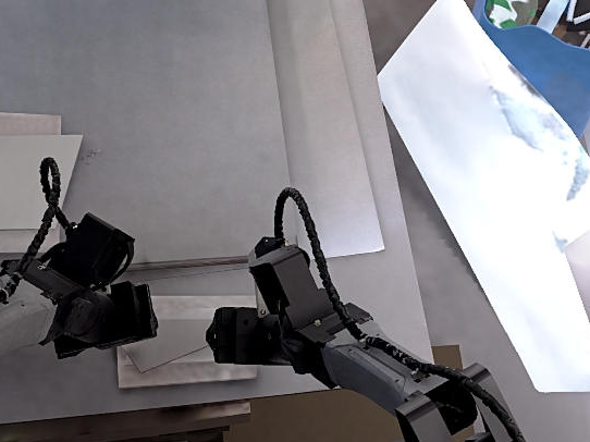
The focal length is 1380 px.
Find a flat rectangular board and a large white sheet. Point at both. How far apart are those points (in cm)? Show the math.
Flat rectangular board: at (205, 373), depth ~ 166.8 cm
Large white sheet: at (466, 155), depth ~ 283.9 cm
Difference across the image ~ 56.3 cm
Depth difference = 283.9 - 166.8 = 117.1 cm
Distance = sqrt(difference across the image**2 + depth difference**2) = sqrt(56.3**2 + 117.1**2) = 129.9 cm
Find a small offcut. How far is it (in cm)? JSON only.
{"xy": [184, 315], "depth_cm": 170.1}
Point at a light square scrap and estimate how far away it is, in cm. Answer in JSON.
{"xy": [21, 124], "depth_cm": 180.1}
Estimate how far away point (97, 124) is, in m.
1.817
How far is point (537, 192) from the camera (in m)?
2.832
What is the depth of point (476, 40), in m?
2.732
